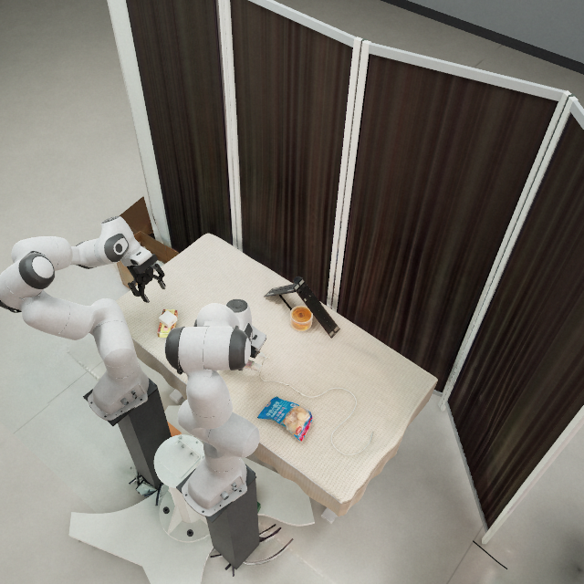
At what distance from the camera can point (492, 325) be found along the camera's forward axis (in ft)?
7.812

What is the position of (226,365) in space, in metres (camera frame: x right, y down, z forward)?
(-0.163, 0.184, 1.538)

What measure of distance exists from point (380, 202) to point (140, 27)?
45.06 inches

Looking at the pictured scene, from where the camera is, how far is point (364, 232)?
2461 millimetres

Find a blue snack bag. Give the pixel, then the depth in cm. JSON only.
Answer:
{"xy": [295, 415], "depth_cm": 214.4}

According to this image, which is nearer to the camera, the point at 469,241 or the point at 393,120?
the point at 393,120

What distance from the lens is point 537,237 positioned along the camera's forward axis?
1.982 meters

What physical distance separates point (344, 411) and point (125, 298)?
3.303ft

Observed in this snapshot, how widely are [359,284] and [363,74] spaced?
0.994m

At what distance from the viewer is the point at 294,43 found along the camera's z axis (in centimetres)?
208.8

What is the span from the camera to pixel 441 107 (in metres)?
1.931

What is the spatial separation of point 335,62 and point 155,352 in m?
1.232

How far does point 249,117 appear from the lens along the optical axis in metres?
2.491

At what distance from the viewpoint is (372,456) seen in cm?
209.9

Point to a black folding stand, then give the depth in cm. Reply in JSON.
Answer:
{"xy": [305, 294], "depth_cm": 237.2}

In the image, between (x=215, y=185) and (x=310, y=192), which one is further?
(x=215, y=185)

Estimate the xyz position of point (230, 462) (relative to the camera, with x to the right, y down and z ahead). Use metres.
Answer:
(-0.187, 0.516, 1.866)

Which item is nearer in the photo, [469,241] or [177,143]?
[469,241]

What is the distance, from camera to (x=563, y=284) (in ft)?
6.073
